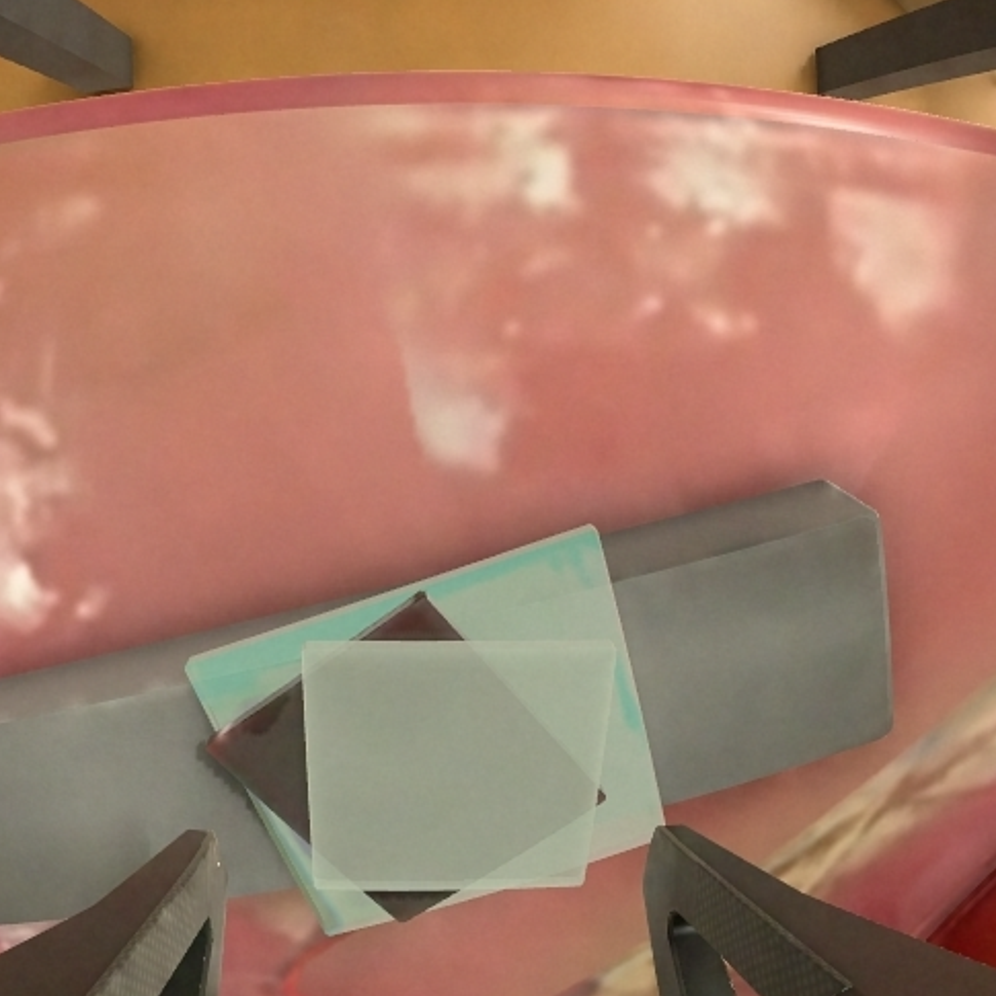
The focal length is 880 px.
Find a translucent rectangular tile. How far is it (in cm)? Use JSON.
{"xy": [452, 808], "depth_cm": 15.3}
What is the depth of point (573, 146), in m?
0.144
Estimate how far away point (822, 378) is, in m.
0.157
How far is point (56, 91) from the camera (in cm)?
62.9
